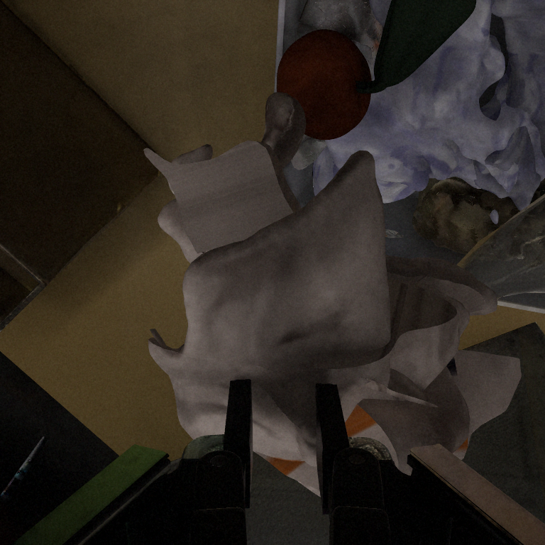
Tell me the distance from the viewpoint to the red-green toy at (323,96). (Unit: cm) 41.2 centimetres
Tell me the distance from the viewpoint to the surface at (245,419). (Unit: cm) 16.8 centimetres
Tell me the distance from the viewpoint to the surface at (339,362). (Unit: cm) 19.8 centimetres
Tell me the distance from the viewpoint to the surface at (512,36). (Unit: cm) 45.9 centimetres
